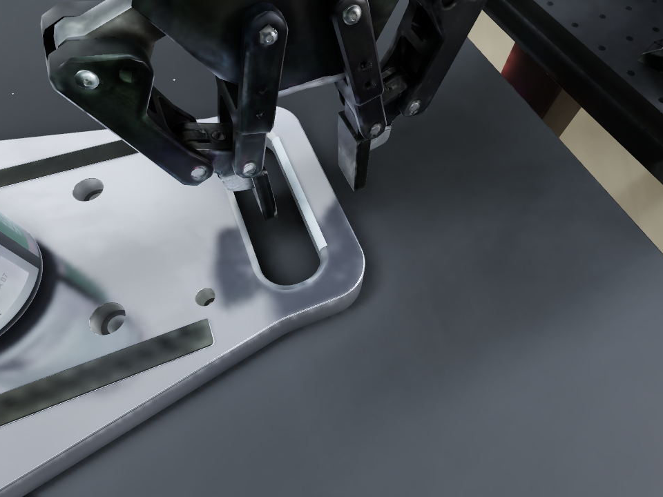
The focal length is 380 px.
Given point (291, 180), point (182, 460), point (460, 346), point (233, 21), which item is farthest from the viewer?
point (291, 180)

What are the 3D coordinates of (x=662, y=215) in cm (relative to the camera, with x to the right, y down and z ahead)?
(99.1, -10.0, 109.0)

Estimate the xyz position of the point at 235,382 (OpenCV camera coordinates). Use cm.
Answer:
(-4.1, 5.9, 17.1)

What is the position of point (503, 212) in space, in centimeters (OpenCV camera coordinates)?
(9.8, -2.0, 21.3)

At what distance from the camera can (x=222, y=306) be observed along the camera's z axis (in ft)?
0.547

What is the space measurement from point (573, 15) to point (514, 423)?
315 mm

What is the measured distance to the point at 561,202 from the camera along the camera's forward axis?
0.712 feet

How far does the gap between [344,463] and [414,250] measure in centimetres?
10.5

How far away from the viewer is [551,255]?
0.201 m

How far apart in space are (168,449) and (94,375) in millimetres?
41

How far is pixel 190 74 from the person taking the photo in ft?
0.864

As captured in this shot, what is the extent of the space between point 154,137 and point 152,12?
37 millimetres

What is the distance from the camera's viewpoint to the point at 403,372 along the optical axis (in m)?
0.173

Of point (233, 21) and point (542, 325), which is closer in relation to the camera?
point (233, 21)

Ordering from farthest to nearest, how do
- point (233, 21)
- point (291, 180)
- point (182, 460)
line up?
point (291, 180) > point (182, 460) > point (233, 21)

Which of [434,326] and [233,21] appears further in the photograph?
[434,326]

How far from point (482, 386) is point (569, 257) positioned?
0.293 ft

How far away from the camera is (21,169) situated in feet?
0.654

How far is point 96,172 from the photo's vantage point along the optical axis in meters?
0.199

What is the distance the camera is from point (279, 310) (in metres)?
0.166

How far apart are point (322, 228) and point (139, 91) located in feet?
0.311

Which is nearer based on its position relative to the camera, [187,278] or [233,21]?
[233,21]

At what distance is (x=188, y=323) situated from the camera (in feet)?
0.535
